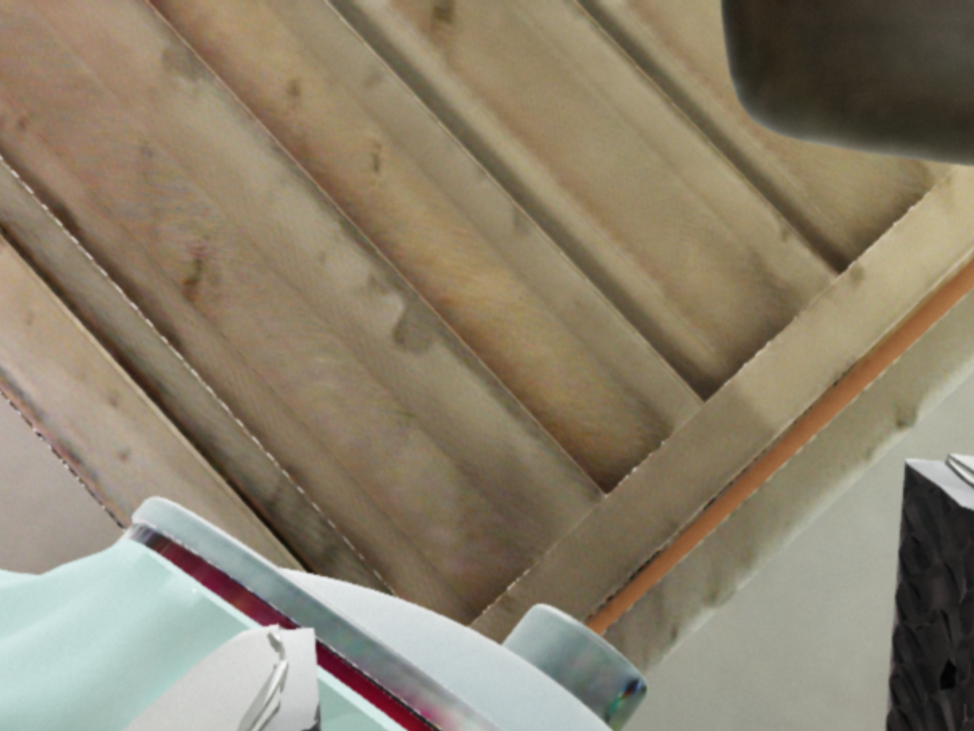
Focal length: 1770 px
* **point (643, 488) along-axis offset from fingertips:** 36.8 centimetres.
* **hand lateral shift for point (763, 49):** Right by 2.4 centimetres.
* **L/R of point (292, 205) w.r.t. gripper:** Left.
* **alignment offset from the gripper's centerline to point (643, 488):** Right by 0.6 centimetres and down by 17.0 centimetres.
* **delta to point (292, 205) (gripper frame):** Left by 10.3 centimetres, down by 9.6 centimetres and forward by 41.7 centimetres.
